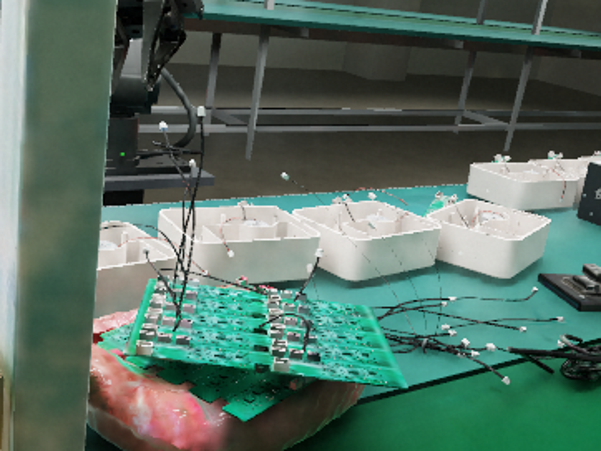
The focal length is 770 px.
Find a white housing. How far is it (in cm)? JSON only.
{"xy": [530, 184], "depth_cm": 99.4}
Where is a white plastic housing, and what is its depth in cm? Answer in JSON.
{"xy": [503, 256], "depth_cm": 72.8}
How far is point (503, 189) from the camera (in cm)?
100.7
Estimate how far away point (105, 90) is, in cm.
32.7
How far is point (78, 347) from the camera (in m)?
0.36
